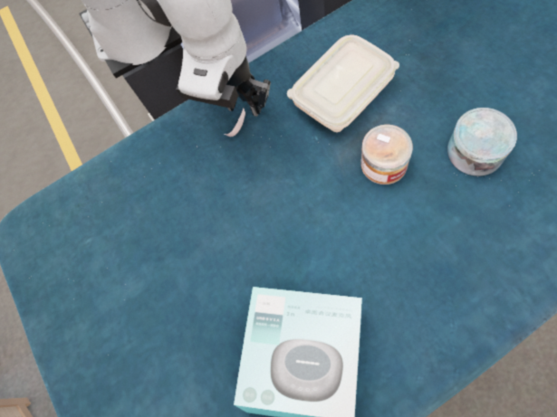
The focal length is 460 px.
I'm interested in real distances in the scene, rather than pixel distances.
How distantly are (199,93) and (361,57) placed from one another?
0.332m

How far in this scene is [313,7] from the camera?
1.192m

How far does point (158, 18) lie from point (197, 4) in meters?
0.098

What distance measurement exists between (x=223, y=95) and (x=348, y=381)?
450 millimetres

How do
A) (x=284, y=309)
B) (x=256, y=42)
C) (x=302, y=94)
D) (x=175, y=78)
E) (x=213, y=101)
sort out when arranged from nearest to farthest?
(x=284, y=309)
(x=213, y=101)
(x=302, y=94)
(x=175, y=78)
(x=256, y=42)

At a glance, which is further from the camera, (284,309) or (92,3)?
(92,3)

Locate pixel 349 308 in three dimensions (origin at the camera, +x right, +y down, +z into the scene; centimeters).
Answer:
(10.2, 14.3, 66.4)

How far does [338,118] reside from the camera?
815 mm

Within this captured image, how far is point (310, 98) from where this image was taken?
829mm

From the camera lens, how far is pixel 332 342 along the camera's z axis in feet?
2.135

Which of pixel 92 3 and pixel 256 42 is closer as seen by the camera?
pixel 92 3

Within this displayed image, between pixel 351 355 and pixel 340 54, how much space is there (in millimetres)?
535

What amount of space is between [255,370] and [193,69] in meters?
0.444

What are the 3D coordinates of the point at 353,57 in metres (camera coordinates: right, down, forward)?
(0.140, -0.280, 0.847)

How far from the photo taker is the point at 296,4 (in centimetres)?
143.0

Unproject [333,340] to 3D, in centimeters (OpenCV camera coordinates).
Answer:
(7.8, 18.6, 65.1)

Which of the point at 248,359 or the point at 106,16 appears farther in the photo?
the point at 106,16

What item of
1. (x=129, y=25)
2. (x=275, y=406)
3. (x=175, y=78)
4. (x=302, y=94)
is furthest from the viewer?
(x=175, y=78)

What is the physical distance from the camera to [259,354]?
2.163 ft

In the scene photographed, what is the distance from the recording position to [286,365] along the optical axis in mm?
649

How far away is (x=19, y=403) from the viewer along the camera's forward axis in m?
1.443

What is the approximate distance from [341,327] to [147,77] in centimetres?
69.6

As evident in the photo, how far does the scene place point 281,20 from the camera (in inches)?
45.35
